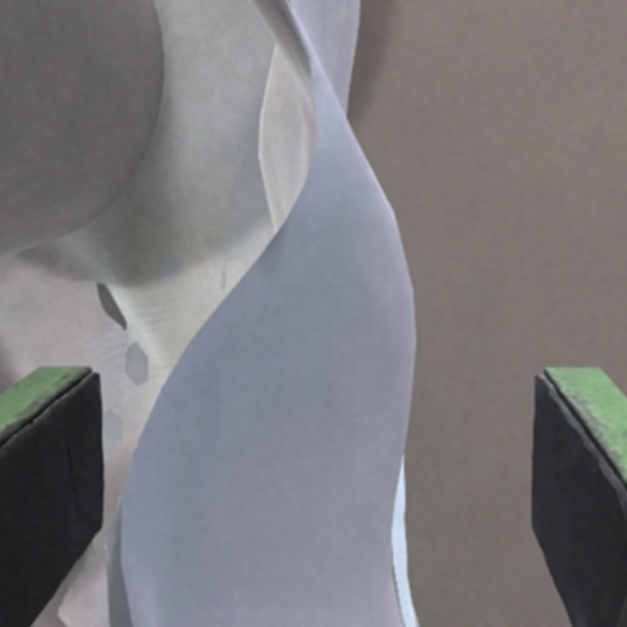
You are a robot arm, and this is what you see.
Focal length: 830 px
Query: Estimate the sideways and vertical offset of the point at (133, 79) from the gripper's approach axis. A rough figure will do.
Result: 11 cm to the left, then 7 cm up.
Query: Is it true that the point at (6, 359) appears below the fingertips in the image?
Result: No.
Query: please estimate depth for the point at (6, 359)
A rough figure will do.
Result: 50 cm.
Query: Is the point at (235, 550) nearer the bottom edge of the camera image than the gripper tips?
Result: Yes.
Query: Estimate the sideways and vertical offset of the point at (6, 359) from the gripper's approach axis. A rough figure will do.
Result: 21 cm to the left, then 9 cm down.
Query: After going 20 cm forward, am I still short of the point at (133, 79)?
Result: Yes.
